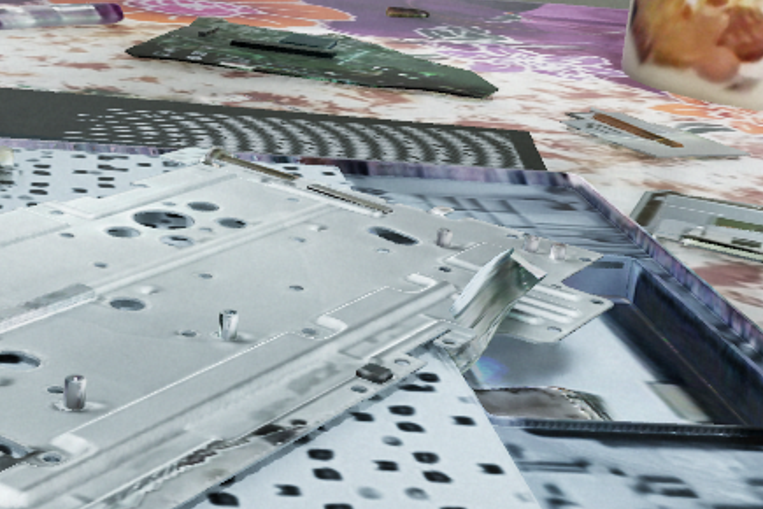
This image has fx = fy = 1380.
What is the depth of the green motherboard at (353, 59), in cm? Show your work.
Actual span ≈ 17.3 cm
Endpoints: (158, 35), (480, 76)
Span in the image = sqrt((480 - 158)^2 + (76 - 35)^2) = 325 px
Distance from the camera = focal length * actual span / span in the image = 1380 * 17.3 / 325 = 73.5 cm
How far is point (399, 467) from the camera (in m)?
0.244
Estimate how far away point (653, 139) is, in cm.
61.3
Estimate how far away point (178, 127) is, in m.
0.529
